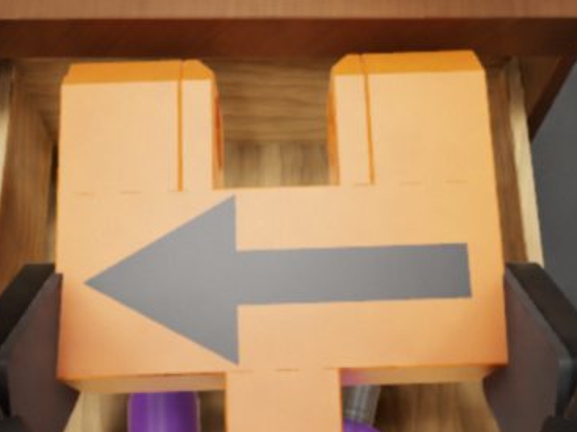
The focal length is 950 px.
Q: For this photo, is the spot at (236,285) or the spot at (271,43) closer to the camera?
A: Closer: the spot at (236,285)
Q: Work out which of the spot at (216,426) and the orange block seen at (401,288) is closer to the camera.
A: Looks like the orange block seen at (401,288).
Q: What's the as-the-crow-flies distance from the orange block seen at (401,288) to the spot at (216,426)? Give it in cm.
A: Somewhere around 7.4 cm.
